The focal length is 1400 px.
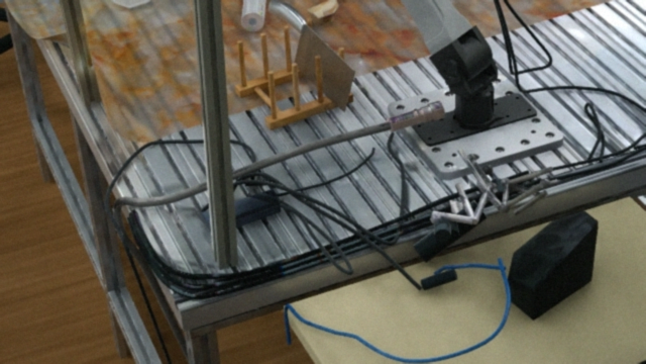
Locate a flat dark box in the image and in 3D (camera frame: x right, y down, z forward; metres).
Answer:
[248,209], at (-0.112, 0.042, 2.119)

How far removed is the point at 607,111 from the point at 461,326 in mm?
547

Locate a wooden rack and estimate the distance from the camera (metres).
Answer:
(294,114), 2.326 metres

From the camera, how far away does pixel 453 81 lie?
220.4 centimetres

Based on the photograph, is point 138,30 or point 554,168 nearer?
point 554,168

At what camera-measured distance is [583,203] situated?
2182 millimetres

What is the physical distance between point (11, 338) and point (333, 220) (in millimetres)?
1229

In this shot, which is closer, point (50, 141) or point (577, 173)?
point (577, 173)

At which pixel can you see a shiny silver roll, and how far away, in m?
[250,14], 2.554 m

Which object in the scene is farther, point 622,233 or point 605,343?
point 622,233

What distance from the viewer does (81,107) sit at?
2407 mm

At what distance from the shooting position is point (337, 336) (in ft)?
6.42

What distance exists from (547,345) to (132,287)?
1.45 m

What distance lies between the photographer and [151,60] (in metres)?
2.52

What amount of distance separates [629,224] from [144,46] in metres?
0.96

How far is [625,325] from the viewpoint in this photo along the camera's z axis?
194.4 centimetres

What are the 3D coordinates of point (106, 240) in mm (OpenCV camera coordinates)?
(-435, 117, 2814)

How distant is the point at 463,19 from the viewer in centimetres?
221.6

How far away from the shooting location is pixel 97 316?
309.8 centimetres

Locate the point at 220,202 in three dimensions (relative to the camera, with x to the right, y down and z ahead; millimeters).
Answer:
(-144, 29, 1971)
